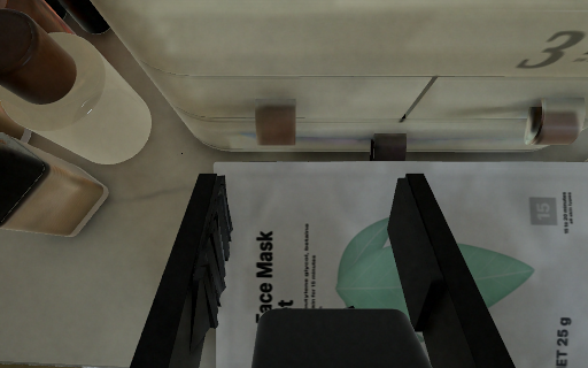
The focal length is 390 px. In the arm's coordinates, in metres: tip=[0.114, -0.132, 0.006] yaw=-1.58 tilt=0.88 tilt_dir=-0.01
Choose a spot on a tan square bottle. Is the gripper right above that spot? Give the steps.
Tan square bottle: pixel (37, 212)
Spot straight below the gripper: (305, 219)
Gap right in the image ≈ -0.136 m
Gap up in the image ≈ 0.004 m
Image right, in the arm's axes = (cos(yaw), sin(yaw)) = (cos(-1.58), sin(-1.58)) = (-0.009, -1.000)
Image up, in the arm's axes = (-sin(yaw), cos(yaw)) = (1.000, -0.009)
Move = gap right · image right + gap up · image up = -0.136 · (-0.009, -1.000) + 0.004 · (1.000, -0.009) = (0.005, 0.136) m
Goal = tip + move = (0.114, -0.132) + (0.005, 0.136) = (0.119, 0.004) m
Distance to move = √(0.005² + 0.136²) = 0.136 m
Lined up (within 0.02 m)? 0.136 ≥ 0.02, so no
